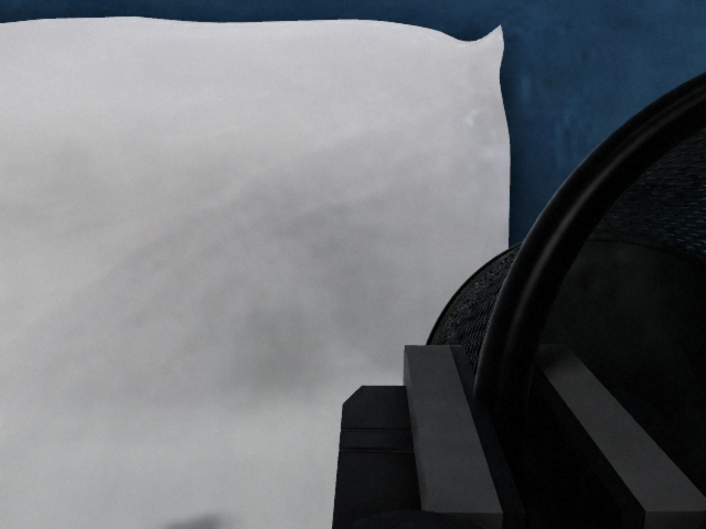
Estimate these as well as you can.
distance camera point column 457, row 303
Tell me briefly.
Roughly 16 cm from the viewpoint.
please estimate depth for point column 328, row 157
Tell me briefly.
Around 25 cm.
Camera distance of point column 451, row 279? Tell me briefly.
Somewhere near 25 cm.
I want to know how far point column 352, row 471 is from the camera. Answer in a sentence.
I'd estimate 6 cm.
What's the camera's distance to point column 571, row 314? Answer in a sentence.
It's roughly 16 cm from the lens.
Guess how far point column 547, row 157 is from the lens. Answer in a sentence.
The camera is 26 cm from point column 547, row 157.
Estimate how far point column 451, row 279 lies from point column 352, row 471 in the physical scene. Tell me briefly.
Best guess: 19 cm.
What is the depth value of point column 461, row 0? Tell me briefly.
Maybe 28 cm.
